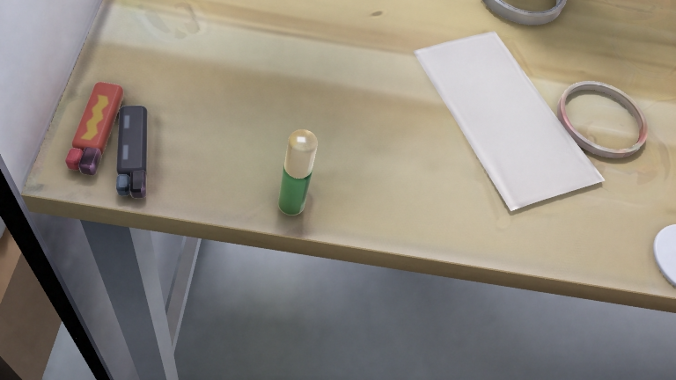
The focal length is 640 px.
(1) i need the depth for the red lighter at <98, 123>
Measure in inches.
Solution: Maybe 18.6 inches.
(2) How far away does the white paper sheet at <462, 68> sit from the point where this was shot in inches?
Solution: The camera is 22.8 inches from the white paper sheet at <462, 68>.
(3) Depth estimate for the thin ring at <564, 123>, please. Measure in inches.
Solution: Depth: 21.9 inches.
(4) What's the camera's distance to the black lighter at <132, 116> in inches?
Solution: Maybe 18.9 inches.
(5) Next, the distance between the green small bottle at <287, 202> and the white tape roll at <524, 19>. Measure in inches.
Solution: The distance is about 12.8 inches.
